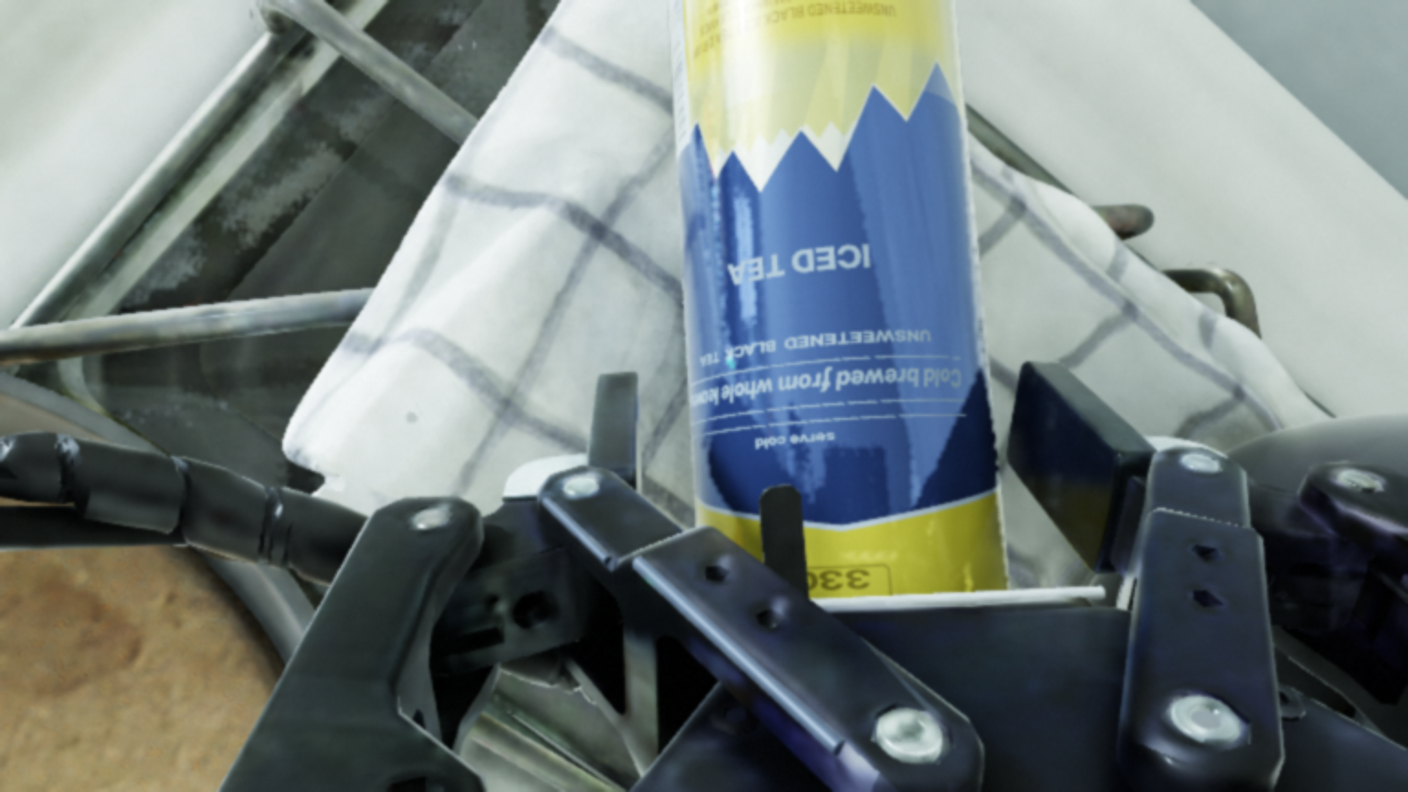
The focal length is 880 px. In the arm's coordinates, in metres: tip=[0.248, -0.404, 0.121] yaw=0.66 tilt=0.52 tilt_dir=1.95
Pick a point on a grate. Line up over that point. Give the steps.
Grate: pixel (22, 341)
Where the gripper would land: (778, 406)
Error right in the picture ≈ -0.151 m
Error up in the picture ≈ 0.017 m
Picture right, in the arm's axes = (cos(yaw), sin(yaw)) = (cos(0.66), sin(0.66)) = (0.790, 0.613)
Picture up, in the arm's axes = (-sin(yaw), cos(yaw)) = (-0.613, 0.790)
Move = error right × picture right + error up × picture up = -0.151 × (0.790, 0.613) + 0.017 × (-0.613, 0.790) = (-0.130, -0.079) m
Goal = tip + move = (0.248, -0.404) + (-0.130, -0.079) = (0.118, -0.483) m
Distance to move = √((-0.130)² + (-0.079)²) = 0.152 m
Lined up before moving (within 0.02 m)? 0.152 ≥ 0.02, so no
